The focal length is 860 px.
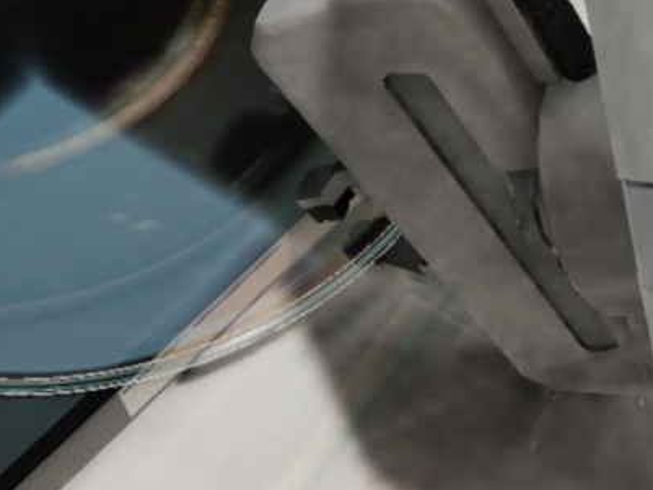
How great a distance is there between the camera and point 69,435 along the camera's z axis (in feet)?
1.025

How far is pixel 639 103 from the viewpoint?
137 mm

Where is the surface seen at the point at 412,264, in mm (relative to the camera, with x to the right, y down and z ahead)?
(35, 8, 350)

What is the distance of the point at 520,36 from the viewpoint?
0.793 ft

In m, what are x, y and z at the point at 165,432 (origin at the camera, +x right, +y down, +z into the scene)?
(-0.071, 0.082, 0.371)

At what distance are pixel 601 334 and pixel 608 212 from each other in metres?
0.101

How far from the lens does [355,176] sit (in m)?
0.299

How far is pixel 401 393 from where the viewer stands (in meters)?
0.383

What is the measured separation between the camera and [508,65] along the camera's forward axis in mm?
242

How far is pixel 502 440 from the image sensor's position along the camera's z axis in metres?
0.371

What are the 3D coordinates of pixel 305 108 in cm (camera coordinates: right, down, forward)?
(-0.7, -4.3, 27.9)

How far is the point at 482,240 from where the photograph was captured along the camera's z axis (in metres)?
0.298

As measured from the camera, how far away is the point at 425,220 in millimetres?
302

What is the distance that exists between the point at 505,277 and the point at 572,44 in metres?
0.099
